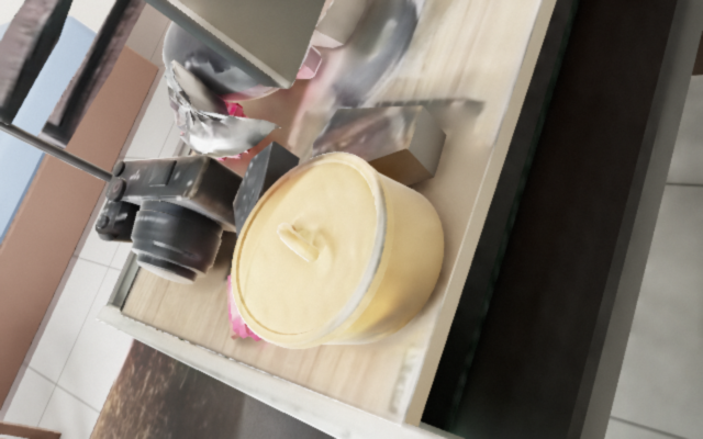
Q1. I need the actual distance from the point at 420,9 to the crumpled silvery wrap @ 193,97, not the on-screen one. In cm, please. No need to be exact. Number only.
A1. 17

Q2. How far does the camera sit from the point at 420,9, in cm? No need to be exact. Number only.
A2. 45

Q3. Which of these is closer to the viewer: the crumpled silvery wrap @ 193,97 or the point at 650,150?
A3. crumpled silvery wrap @ 193,97

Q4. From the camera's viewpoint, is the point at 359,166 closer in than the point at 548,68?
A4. yes

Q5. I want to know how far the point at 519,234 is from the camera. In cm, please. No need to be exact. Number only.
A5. 54

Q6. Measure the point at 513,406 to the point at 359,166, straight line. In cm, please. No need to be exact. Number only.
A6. 26

